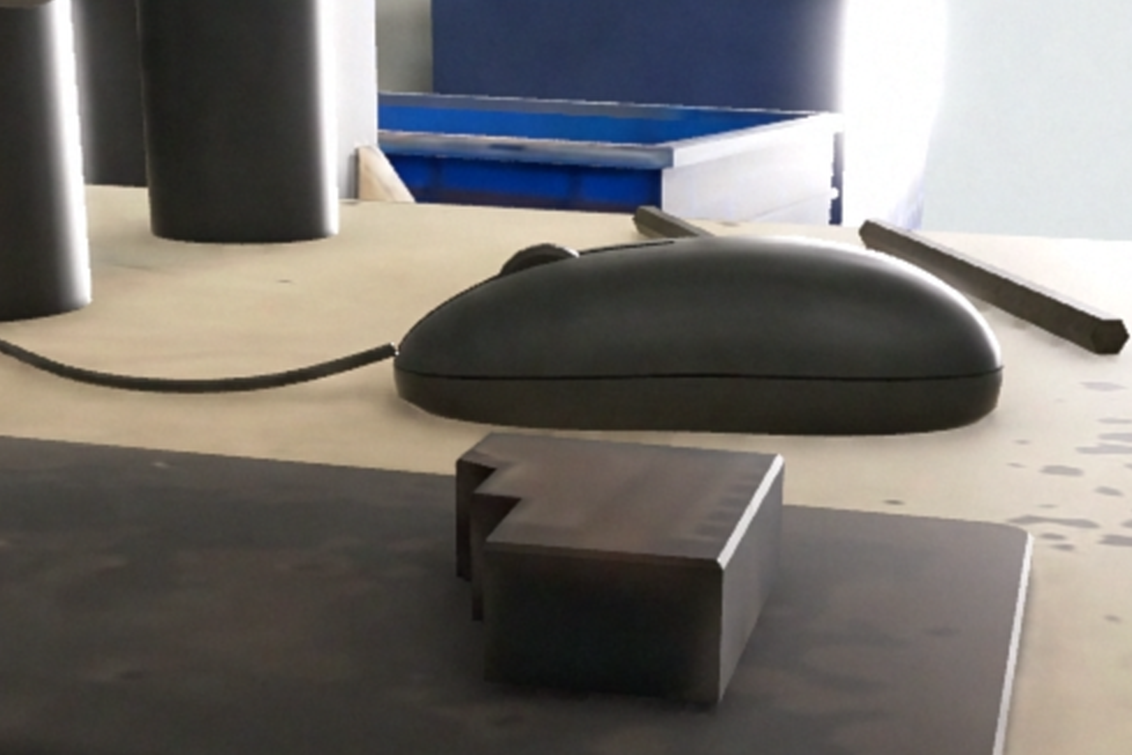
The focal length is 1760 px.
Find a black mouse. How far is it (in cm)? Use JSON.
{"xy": [626, 339], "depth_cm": 32.9}
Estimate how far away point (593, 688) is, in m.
0.19
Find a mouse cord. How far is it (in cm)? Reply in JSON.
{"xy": [123, 383], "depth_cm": 35.3}
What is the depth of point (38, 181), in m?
0.42
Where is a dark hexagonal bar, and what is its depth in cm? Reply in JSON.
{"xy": [1084, 323], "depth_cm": 42.2}
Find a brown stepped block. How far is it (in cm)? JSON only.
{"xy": [642, 556], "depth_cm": 18.7}
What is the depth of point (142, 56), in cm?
56.0
